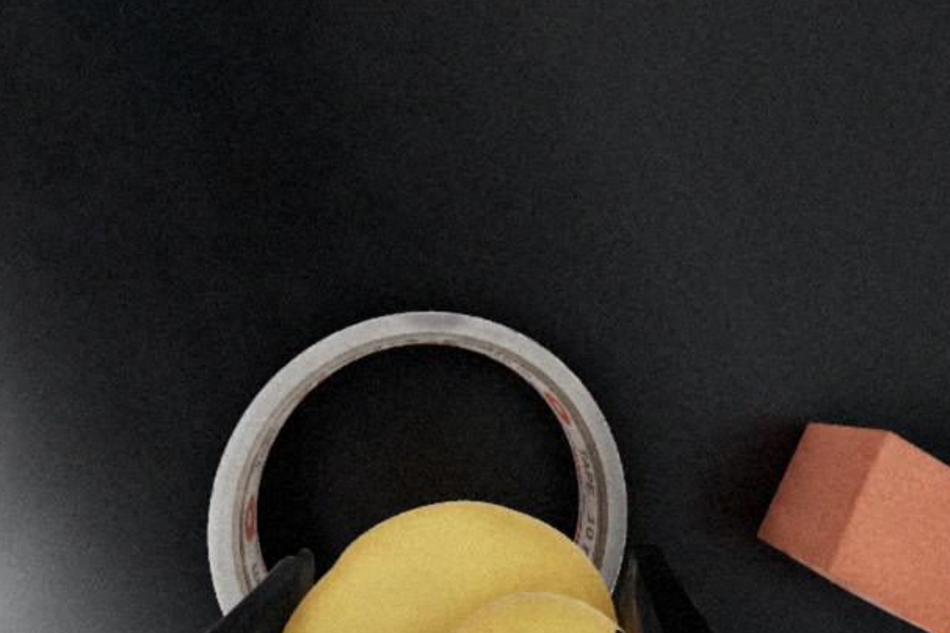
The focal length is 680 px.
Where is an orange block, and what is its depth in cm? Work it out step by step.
Position in the image: (852, 492)
Endpoints: (848, 592), (920, 449)
Size in the image = sqrt((920 - 848)^2 + (592 - 449)^2) = 160 px
Actual size: about 3.9 cm
Depth = focal length * actual size / size in the image = 680 * 3.9 / 160 = 16.6 cm
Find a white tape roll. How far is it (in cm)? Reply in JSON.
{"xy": [234, 569], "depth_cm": 13.8}
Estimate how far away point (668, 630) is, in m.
0.083
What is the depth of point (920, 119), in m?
0.204
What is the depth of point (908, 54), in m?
0.205
